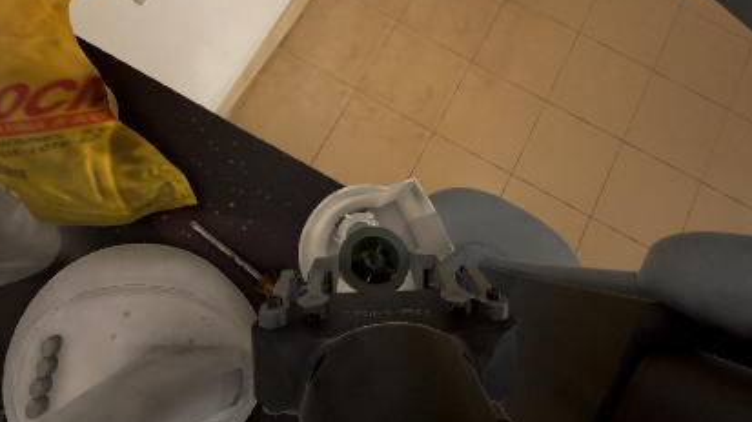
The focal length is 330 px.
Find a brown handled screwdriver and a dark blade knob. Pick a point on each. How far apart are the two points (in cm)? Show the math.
Brown handled screwdriver: pixel (272, 279), depth ≈ 33.6 cm
Dark blade knob: pixel (365, 248), depth ≈ 23.7 cm
Difference in the image plane ≈ 11.3 cm
Depth difference = 33.6 - 23.7 = 9.9 cm
Distance = sqrt(difference in the image plane^2 + depth difference^2) = sqrt(11.3^2 + 9.9^2) = 15.0 cm
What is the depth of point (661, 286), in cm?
22.6
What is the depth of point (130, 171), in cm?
30.8
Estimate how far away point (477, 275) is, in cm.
13.8
